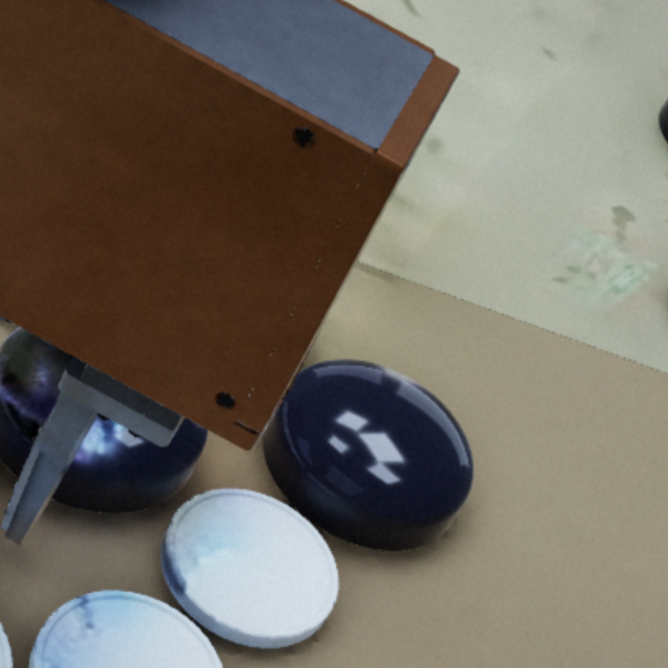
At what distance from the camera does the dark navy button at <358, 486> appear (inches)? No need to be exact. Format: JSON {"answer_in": 19}
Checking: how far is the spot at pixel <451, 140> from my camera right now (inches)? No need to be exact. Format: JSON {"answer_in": 26}
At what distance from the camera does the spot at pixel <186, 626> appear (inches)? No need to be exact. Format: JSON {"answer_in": 18}
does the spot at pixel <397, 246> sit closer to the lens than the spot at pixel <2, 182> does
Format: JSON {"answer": false}
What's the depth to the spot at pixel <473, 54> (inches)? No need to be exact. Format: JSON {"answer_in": 28}
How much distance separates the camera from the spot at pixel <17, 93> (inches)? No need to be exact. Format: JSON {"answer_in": 13}
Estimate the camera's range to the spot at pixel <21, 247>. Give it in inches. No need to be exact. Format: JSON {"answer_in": 14}
